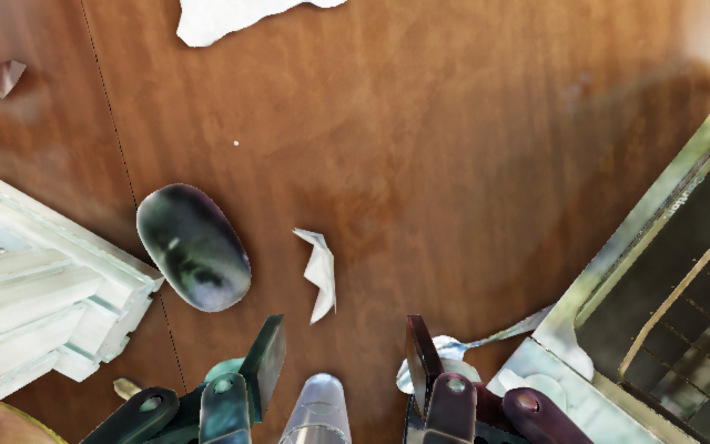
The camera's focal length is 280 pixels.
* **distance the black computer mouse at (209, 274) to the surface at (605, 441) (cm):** 25.3
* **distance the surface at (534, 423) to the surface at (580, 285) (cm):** 18.9
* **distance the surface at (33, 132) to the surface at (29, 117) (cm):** 1.2
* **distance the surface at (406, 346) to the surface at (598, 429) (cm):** 12.2
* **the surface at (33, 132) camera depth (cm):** 22.1
